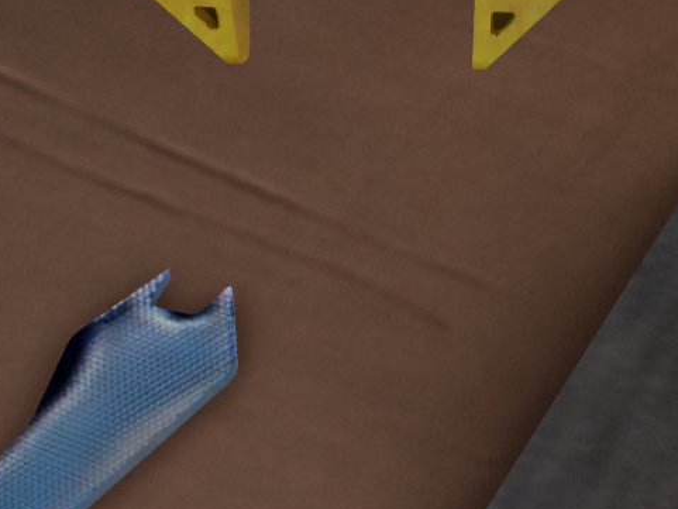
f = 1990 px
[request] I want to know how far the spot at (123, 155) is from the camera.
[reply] Depth: 579 mm.
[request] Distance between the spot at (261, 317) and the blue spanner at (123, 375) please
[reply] Roughly 43 mm in a straight line.
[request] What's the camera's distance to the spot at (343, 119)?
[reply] It's 587 mm away.
